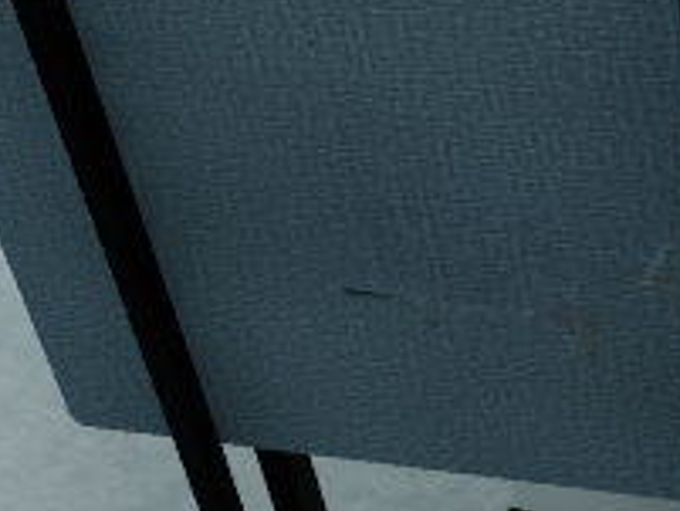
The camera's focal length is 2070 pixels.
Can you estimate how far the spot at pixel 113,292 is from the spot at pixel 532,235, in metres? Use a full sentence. A string stretched from the spot at pixel 532,235 to the spot at pixel 113,292 would measure 0.30 m.
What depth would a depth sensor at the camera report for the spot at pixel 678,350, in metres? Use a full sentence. The spot at pixel 678,350 lies at roughly 1.17 m from the camera.
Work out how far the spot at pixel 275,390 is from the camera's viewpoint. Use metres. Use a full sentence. The camera sees the spot at pixel 275,390 at a depth of 1.31 m.
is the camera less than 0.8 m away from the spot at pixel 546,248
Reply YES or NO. NO
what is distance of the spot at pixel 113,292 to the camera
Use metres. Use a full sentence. The scene depth at the spot at pixel 113,292 is 1.30 m.
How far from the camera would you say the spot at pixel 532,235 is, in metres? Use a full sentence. The depth of the spot at pixel 532,235 is 1.14 m.
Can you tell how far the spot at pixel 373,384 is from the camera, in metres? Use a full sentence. From the viewpoint of this photo, the spot at pixel 373,384 is 1.27 m away.
